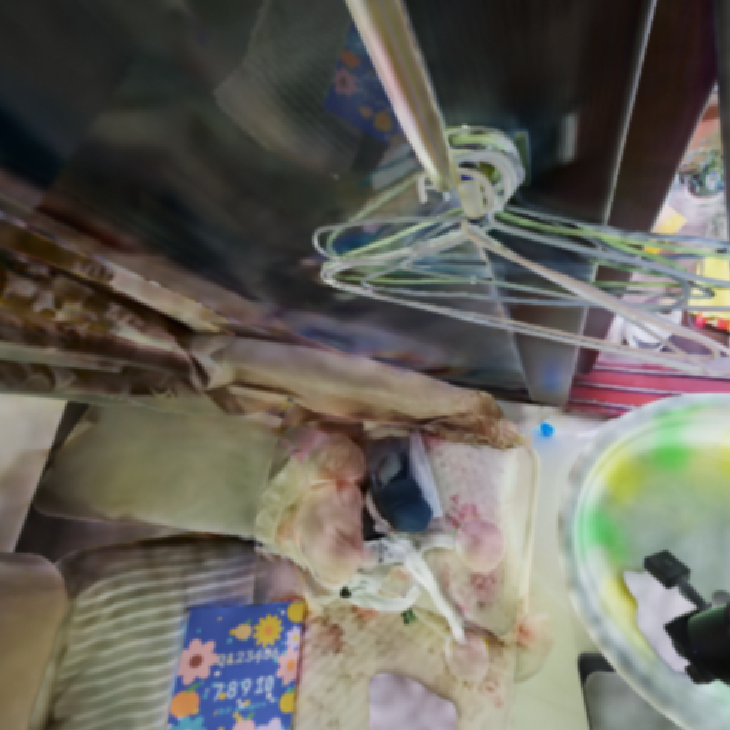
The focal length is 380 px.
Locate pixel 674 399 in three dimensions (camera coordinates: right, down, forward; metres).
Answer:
(0.508, 0.056, 0.567)

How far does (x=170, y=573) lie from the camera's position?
85.0cm

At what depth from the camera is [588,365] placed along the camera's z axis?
0.97m

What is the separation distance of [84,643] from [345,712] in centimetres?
51.6

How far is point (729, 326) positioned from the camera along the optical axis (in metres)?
0.97

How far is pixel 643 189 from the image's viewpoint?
359 millimetres

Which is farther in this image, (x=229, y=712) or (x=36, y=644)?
(x=229, y=712)

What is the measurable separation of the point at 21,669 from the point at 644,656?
1.02 meters

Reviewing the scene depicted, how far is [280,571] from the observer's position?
3.117 feet

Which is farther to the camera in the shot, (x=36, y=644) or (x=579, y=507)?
(x=36, y=644)

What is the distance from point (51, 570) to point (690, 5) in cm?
114.3

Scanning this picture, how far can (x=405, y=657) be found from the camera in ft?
2.51

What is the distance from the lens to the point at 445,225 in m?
0.33

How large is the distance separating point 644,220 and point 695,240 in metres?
0.17

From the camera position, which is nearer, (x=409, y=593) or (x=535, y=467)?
(x=409, y=593)

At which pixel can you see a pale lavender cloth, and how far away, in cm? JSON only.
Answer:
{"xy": [422, 727], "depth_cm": 67.5}

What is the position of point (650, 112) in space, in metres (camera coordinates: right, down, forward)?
(0.234, -0.204, 0.282)

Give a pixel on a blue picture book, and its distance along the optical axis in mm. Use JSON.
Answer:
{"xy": [225, 701], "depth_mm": 807}

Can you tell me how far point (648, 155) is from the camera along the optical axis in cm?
32.0
